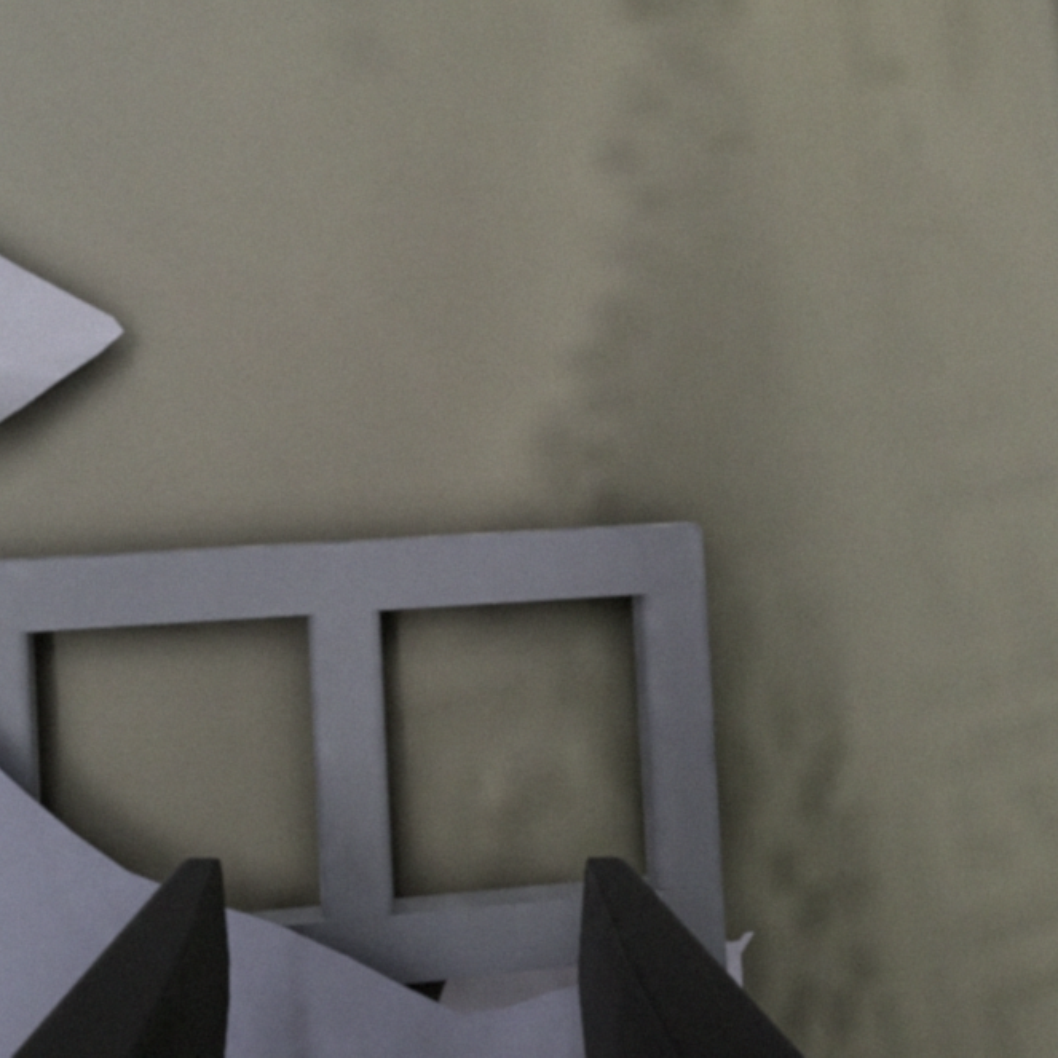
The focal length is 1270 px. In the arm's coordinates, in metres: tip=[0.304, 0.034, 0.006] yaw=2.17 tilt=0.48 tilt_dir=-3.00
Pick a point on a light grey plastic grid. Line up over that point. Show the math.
Light grey plastic grid: at (485, 943)
Where the gripper would land: (324, 793)
Error right in the image ≈ 0.018 m
Error up in the image ≈ -0.017 m
Image right, in the arm's axes = (cos(yaw), sin(yaw)) = (cos(2.17), sin(2.17)) = (-0.564, 0.826)
Image up, in the arm's axes = (-sin(yaw), cos(yaw)) = (-0.826, -0.564)
Move = error right × image right + error up × image up = 0.018 × (-0.564, 0.826) + (-0.017) × (-0.826, -0.564) = (0.004, 0.024) m
Target = tip + move = (0.304, 0.034) + (0.004, 0.024) = (0.308, 0.058) m
Length of the move = √(0.004² + 0.024²) = 0.024 m
Lined up to begin with (within 0.02 m)? 0.024 ≥ 0.02, so no
